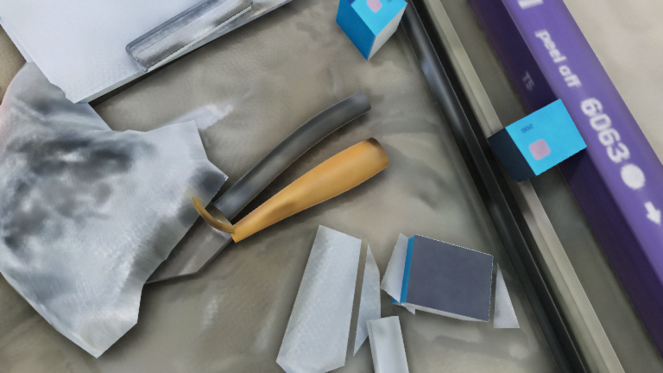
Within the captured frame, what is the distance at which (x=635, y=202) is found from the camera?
0.28 meters

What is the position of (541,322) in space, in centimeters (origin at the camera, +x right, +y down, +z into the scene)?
(13.9, 9.0, 27.5)

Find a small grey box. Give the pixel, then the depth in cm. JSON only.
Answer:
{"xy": [429, 268], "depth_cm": 24.9}

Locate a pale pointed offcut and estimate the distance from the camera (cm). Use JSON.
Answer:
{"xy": [366, 313], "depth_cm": 26.8}

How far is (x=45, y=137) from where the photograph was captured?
256mm

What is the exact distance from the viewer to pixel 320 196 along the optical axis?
0.892ft

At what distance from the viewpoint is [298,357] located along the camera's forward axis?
0.838 ft

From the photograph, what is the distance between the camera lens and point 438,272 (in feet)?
0.82

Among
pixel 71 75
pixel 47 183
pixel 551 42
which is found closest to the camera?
pixel 47 183

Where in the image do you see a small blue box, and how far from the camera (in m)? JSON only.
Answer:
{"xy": [533, 156], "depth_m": 0.274}

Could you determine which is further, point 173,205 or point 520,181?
point 520,181

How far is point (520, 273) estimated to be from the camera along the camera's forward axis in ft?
0.92

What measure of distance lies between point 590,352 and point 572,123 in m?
0.15

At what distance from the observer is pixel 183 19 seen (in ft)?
0.98

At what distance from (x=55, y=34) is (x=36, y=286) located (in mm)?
170

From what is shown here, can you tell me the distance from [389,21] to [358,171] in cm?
11.4

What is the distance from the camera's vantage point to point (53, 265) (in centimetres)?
23.6

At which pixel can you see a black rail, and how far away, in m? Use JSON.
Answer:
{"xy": [453, 83], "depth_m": 0.320}

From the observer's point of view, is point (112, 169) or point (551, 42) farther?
point (551, 42)

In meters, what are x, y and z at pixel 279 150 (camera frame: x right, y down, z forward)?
(-0.035, -0.024, 0.279)

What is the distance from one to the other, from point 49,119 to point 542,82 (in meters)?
0.34

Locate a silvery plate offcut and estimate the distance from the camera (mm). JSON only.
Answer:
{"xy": [325, 344], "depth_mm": 259}

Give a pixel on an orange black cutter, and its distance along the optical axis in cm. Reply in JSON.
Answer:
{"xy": [350, 173], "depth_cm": 27.5}
